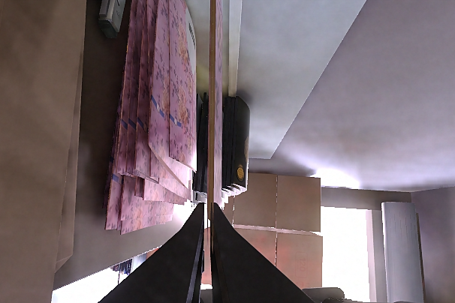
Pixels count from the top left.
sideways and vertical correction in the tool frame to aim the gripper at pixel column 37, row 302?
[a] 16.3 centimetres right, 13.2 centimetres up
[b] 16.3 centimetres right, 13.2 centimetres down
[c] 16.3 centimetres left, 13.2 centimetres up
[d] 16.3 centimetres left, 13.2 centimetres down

[d] 16.3 centimetres left, 13.2 centimetres down

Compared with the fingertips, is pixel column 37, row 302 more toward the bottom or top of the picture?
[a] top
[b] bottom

[b] bottom

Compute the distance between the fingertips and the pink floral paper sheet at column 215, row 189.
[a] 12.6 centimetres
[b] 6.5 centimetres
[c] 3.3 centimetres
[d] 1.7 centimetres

[b] 6.5 centimetres

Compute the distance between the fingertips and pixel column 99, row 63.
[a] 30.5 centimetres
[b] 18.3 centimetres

[a] 30.5 centimetres

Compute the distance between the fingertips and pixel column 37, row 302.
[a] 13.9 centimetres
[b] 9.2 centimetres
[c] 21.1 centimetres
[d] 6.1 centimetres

[c] 21.1 centimetres

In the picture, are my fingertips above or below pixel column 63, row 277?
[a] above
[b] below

[a] above

